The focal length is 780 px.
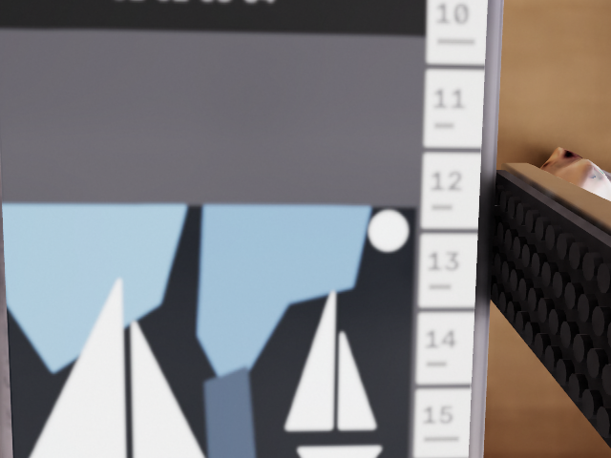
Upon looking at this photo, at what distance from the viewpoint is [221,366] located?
0.116m

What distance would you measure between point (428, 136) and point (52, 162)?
5.4 cm

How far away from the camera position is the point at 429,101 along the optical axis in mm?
113

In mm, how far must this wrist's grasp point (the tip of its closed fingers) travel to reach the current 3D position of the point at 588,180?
157

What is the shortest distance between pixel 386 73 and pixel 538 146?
20.4 centimetres

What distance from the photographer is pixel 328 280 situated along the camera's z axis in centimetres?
11.5

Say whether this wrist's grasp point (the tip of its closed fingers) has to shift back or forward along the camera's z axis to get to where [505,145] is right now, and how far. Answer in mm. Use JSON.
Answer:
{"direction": "forward", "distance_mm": 166}

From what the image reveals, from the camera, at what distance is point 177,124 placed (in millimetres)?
111

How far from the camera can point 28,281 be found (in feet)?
0.370

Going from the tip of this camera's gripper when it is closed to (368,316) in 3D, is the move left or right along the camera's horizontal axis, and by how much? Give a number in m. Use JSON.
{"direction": "right", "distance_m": 0.019}

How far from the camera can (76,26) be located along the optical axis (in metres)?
0.108

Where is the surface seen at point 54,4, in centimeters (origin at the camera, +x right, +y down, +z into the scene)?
(-3.5, -3.1, 10.8)

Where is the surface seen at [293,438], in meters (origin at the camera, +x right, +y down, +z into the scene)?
(-0.002, 0.032, 0.118)

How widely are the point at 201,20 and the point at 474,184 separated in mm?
46

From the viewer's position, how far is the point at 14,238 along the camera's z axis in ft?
0.367

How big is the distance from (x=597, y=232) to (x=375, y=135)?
37 millimetres

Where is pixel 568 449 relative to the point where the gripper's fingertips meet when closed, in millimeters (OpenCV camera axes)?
(116, 91, 178)

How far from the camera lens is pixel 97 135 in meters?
0.111

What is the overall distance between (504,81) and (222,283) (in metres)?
0.213

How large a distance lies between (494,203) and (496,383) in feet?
0.677

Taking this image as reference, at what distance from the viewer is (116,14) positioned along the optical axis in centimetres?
10.9

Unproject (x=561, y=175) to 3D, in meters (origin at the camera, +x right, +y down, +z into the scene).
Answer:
(0.088, -0.018, 0.265)
